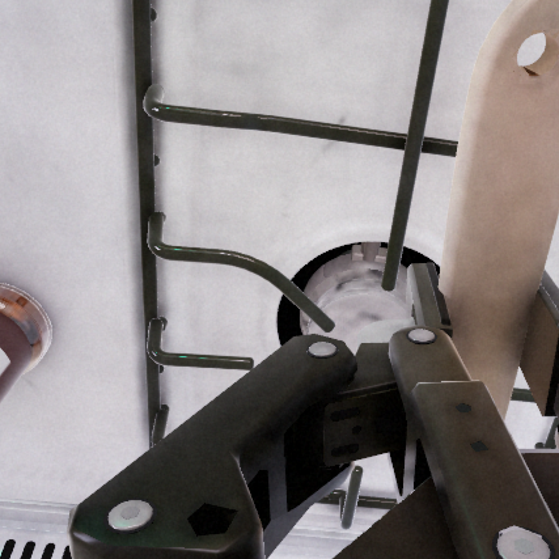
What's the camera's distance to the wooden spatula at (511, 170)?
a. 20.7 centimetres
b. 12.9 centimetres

b

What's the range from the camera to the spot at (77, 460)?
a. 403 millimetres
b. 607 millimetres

a

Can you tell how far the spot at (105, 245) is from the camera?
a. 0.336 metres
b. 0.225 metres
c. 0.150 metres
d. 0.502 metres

a

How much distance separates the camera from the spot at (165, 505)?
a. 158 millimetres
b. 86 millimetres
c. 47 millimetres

b

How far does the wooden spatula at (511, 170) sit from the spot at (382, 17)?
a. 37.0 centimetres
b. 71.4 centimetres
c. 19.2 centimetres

c

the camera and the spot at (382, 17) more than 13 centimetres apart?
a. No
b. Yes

b

